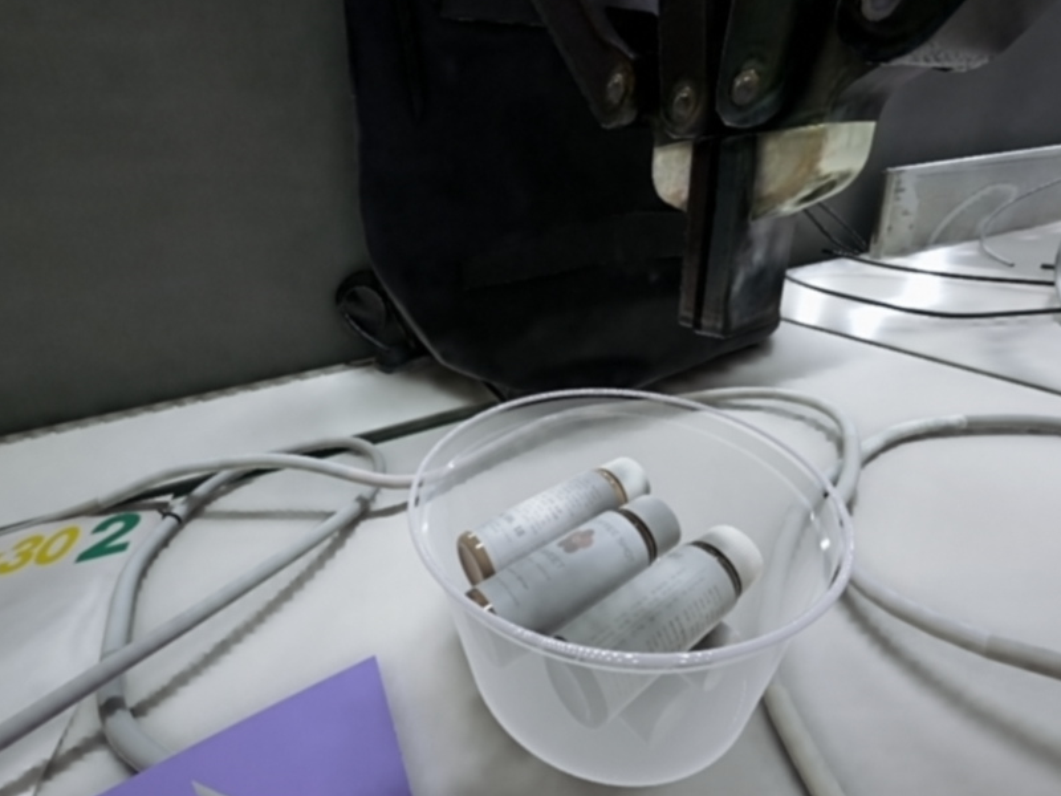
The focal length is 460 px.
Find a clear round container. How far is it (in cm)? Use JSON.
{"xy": [681, 710], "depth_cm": 10.4}
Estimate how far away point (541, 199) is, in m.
0.29
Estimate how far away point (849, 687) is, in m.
0.15
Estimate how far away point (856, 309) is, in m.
0.47
